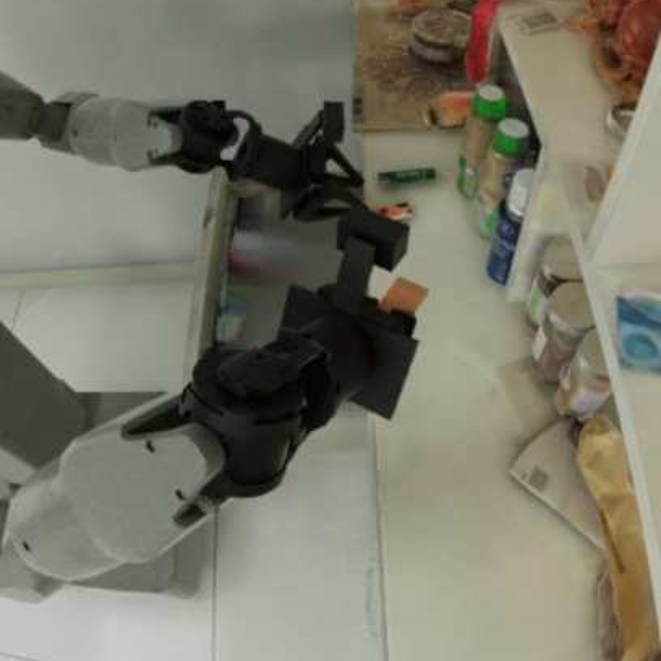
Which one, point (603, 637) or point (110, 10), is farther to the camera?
point (110, 10)

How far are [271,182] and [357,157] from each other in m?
0.853

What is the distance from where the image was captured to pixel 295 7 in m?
1.085

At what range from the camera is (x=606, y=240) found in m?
0.384

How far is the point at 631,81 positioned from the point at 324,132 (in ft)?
1.051

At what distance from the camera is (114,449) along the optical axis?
1.068 ft

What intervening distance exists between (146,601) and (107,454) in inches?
52.35

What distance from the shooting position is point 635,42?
438 millimetres

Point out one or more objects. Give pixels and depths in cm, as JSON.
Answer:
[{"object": "blue spray can", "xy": [504, 256], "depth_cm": 65.7}]

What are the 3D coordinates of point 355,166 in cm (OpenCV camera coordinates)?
(6.2, -42.1, 149.2)

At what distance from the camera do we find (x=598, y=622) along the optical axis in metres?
0.504

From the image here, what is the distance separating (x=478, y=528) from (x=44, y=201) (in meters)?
1.530

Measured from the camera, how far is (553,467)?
0.575m

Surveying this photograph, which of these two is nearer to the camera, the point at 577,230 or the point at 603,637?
the point at 577,230

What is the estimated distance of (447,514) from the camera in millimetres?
580

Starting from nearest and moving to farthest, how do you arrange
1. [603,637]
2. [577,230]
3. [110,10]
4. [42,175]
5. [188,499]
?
1. [188,499]
2. [577,230]
3. [603,637]
4. [110,10]
5. [42,175]

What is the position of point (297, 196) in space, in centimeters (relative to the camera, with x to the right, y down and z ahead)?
(-3.8, -14.9, 65.8)

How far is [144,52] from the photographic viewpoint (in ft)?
3.844
